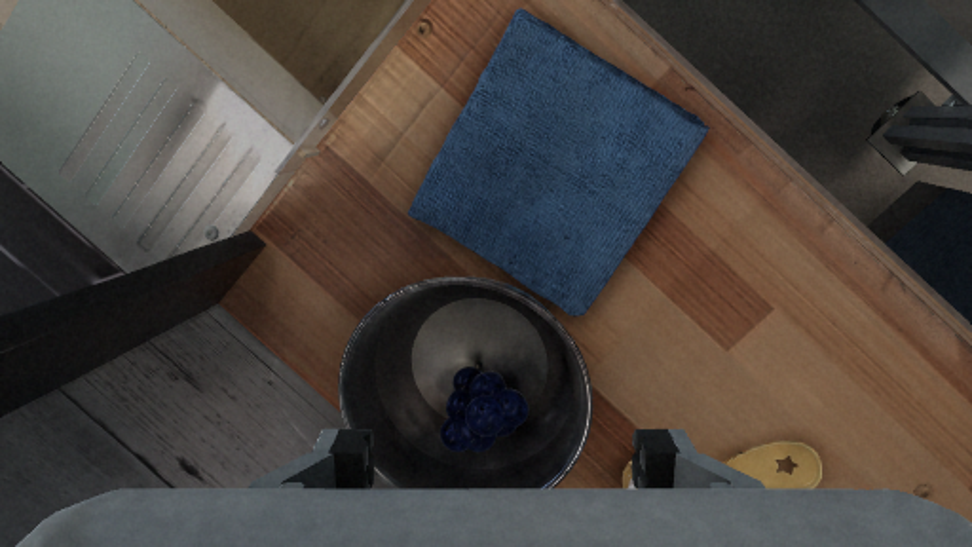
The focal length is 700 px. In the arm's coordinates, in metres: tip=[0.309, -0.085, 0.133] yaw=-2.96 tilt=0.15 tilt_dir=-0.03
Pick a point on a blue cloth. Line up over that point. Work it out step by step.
Blue cloth: at (500, 187)
Where the gripper would land: (536, 316)
Offset right in the image ≈ -0.018 m
Offset up in the image ≈ 0.065 m
Image right, in the arm's axes = (cos(yaw), sin(yaw)) = (cos(-2.96), sin(-2.96)) = (-0.984, -0.181)
Image up, in the arm's axes = (-sin(yaw), cos(yaw)) = (0.181, -0.984)
Move = offset right × image right + offset up × image up = -0.018 × (-0.984, -0.181) + 0.065 × (0.181, -0.984) = (0.029, -0.061) m
Goal = tip + move = (0.309, -0.085) + (0.029, -0.061) = (0.338, -0.146) m
Length of the move = √(0.029² + (-0.061)²) = 0.068 m
Lined up before the move (within 0.02 m)? 0.068 ≥ 0.02, so no
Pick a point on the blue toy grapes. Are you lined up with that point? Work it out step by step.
Blue toy grapes: at (469, 418)
Where the gripper would land: (536, 316)
Offset right in the image ≈ -0.029 m
Offset up in the image ≈ -0.042 m
Image right, in the arm's axes = (cos(yaw), sin(yaw)) = (cos(-2.96), sin(-2.96)) = (-0.984, -0.181)
Image up, in the arm's axes = (-sin(yaw), cos(yaw)) = (0.181, -0.984)
Move = offset right × image right + offset up × image up = -0.029 × (-0.984, -0.181) + (-0.042) × (0.181, -0.984) = (0.021, 0.047) m
Goal = tip + move = (0.309, -0.085) + (0.021, 0.047) = (0.330, -0.038) m
Length of the move = √(0.021² + 0.047²) = 0.051 m
Lined up (within 0.02 m)? 0.051 ≥ 0.02, so no
